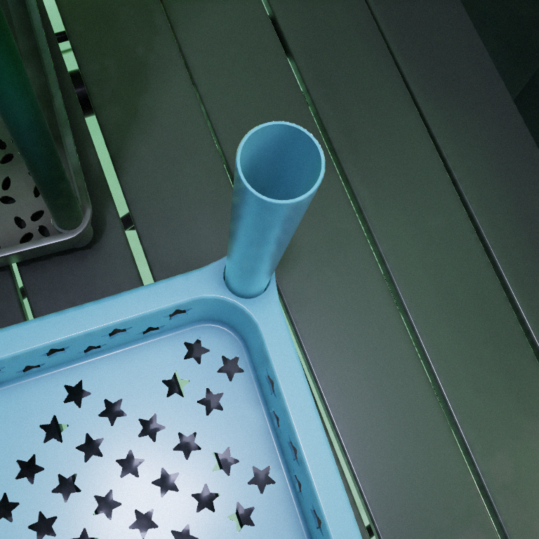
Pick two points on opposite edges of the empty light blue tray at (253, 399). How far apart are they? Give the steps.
True size ≈ 10.9 cm
Edge pixels: (181, 273), (181, 531)
Size in the image = 531 - 273 = 258 px
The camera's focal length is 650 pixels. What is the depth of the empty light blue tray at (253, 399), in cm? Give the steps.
Distance = focal length * true size / size in the image = 650 * 10.9 / 258 = 27.5 cm
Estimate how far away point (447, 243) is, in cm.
35.3
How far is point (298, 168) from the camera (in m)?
0.176
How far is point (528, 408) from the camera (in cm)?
33.4
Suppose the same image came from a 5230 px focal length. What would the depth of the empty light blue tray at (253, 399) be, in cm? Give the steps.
Distance = focal length * true size / size in the image = 5230 * 10.9 / 258 = 221.0 cm
